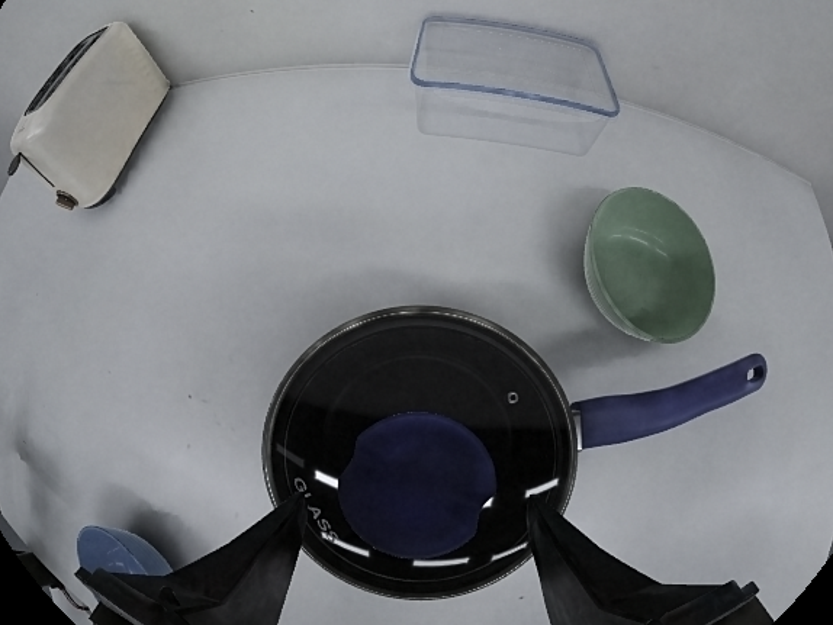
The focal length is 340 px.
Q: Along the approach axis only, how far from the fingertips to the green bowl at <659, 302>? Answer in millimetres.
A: approximately 169 millimetres
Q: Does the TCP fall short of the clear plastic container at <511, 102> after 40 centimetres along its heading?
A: no
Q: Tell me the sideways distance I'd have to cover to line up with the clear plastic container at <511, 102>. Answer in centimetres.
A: 7.9 centimetres to the right
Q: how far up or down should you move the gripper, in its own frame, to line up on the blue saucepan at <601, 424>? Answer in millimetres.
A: 16 millimetres down
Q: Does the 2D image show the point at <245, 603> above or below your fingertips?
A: below
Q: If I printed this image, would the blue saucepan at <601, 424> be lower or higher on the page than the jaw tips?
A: higher
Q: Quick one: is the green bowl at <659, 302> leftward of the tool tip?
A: no
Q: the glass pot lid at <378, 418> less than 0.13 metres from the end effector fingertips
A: yes
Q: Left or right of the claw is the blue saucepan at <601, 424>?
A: right
